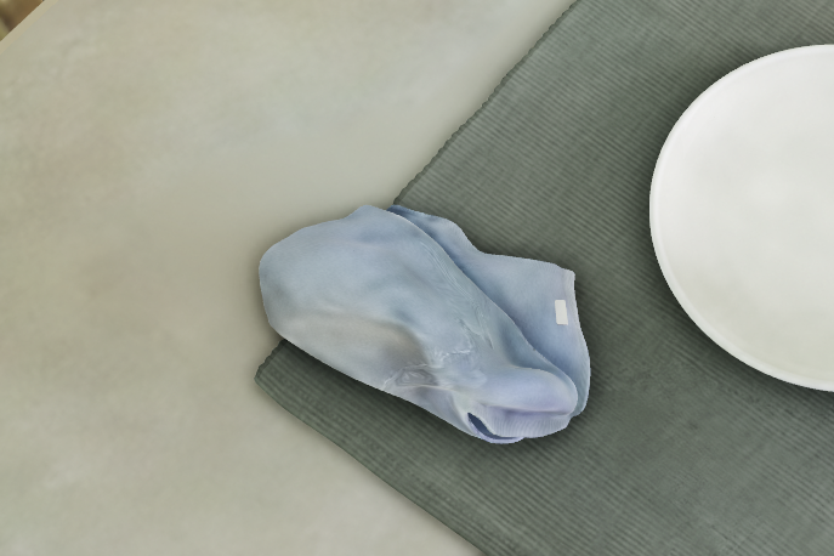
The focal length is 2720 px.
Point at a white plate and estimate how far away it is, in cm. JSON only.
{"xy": [775, 175], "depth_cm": 141.5}
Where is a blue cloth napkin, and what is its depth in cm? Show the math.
Pixel: (499, 317)
Edges: (269, 248), (589, 381)
Apparent span = √((589 − 269)² + (381 − 248)²) = 347 px
True span ≈ 17.8 cm
Depth = focal length × true span / apparent span = 2720 × 17.8 / 347 = 139.5 cm
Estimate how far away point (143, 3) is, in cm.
150.1
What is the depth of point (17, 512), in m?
1.367
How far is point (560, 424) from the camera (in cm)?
135.3
